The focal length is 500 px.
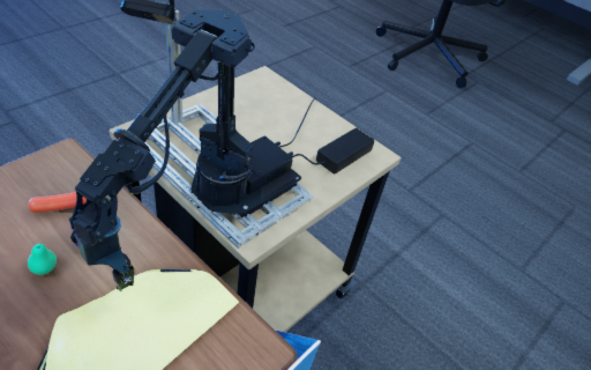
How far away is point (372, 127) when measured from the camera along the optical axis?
228.5cm

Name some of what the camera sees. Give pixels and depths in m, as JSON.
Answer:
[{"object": "red toy sausage", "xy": [37, 207], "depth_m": 0.875}, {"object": "green toy pear", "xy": [42, 263], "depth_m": 0.783}]

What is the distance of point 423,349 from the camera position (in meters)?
1.52

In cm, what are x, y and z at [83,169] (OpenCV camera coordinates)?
(-41.3, -3.0, 98.0)

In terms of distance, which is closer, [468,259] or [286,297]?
[286,297]

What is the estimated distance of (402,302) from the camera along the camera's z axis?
1635 mm

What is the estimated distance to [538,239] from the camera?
1915mm

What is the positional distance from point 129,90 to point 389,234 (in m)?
1.31

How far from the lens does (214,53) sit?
0.68 meters

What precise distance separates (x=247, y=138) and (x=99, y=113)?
1.19 metres

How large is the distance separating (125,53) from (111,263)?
2023mm

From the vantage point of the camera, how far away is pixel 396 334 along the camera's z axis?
5.078 feet

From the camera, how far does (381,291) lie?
165.3 centimetres

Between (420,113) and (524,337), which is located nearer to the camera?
(524,337)

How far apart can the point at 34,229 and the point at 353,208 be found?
1.24 metres

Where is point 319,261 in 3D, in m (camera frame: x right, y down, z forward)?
(0.072, 0.233, 1.523)

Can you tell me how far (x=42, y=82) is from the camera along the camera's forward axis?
2.21m

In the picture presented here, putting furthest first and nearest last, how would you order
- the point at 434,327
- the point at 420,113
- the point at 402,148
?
the point at 420,113 > the point at 402,148 > the point at 434,327
